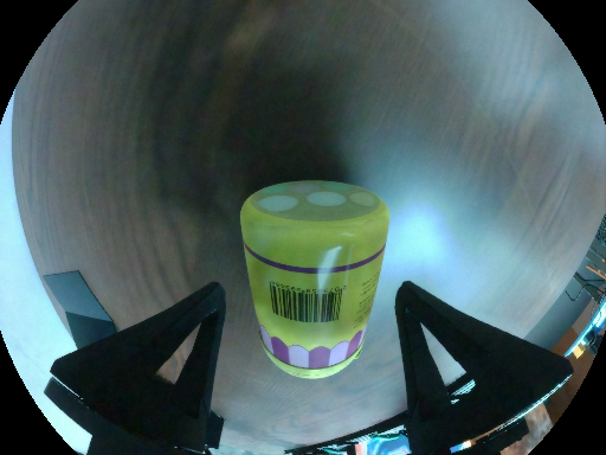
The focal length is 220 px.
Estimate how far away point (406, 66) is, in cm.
8.1
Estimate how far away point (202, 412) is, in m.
0.06
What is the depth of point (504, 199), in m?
0.11
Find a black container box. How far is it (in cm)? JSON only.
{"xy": [94, 328], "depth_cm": 19.3}
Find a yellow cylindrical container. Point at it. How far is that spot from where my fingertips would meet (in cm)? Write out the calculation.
Where the fingertips would meet: at (310, 293), depth ≈ 9.7 cm
Yellow cylindrical container: at (297, 282), depth ≈ 6.5 cm
Forward = object depth - fingertip depth = 6.5 - 9.7 = -3.2 cm
Right of the fingertips ≈ -0.5 cm
Down from the fingertips ≈ -1.3 cm
Distance = sqrt(forward^2 + right^2 + down^2) = sqrt((-3.2)^2 + (-0.5)^2 + (-1.3)^2) = 3.5 cm
